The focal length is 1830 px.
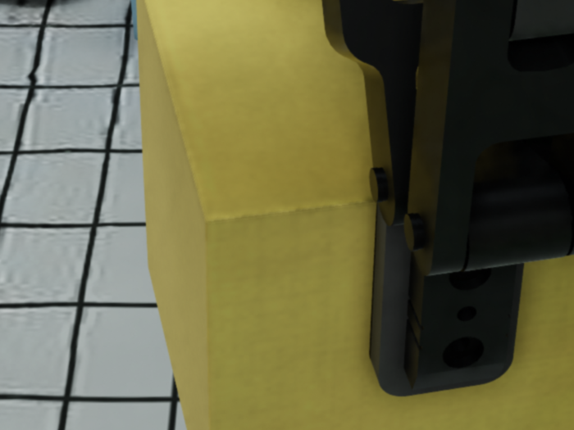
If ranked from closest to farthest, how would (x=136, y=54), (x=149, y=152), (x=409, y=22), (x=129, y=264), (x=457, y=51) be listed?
(x=457, y=51) < (x=409, y=22) < (x=149, y=152) < (x=129, y=264) < (x=136, y=54)

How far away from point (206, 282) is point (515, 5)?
8.0cm

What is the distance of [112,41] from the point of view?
0.82 metres

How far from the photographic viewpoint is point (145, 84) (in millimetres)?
324

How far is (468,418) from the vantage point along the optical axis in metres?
0.30

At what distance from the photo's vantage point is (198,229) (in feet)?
0.90

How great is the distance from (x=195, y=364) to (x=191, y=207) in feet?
0.11

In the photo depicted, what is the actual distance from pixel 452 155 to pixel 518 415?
9.4 centimetres

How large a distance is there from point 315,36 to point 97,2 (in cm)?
55.6

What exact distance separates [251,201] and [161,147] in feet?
0.16

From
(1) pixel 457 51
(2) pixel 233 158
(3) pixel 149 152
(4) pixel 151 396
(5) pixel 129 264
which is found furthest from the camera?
(5) pixel 129 264

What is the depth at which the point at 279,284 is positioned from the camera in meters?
0.28

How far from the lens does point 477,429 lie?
0.31m

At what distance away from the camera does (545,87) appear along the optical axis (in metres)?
0.22

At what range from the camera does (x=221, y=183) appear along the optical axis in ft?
0.89

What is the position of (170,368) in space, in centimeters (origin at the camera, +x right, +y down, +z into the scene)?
(-4.2, 5.5, 65.4)

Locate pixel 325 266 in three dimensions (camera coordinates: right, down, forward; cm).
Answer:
(0.6, 0.8, 27.6)

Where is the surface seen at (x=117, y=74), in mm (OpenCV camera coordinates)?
(-74, -61, 799)

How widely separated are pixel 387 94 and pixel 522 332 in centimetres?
6.1

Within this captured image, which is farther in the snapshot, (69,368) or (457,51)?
(69,368)

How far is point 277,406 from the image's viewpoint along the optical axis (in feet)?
0.96

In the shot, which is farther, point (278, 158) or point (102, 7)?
point (102, 7)

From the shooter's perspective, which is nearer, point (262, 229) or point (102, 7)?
point (262, 229)
